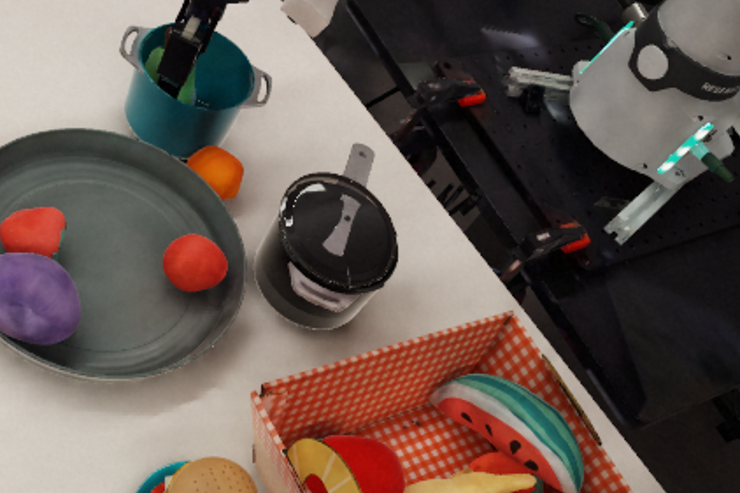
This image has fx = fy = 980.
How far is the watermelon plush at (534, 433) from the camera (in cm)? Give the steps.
True span ≈ 12.4 cm
Edge pixels: (453, 378), (583, 467)
Span in the image = √((583 − 453)² + (467 − 378)²) = 158 px
Distance from the camera = focal length × true span ÷ span in the image = 980 × 12.4 ÷ 158 = 76.9 cm
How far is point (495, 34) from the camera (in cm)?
124.5
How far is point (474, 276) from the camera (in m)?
0.991
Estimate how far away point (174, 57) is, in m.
0.828
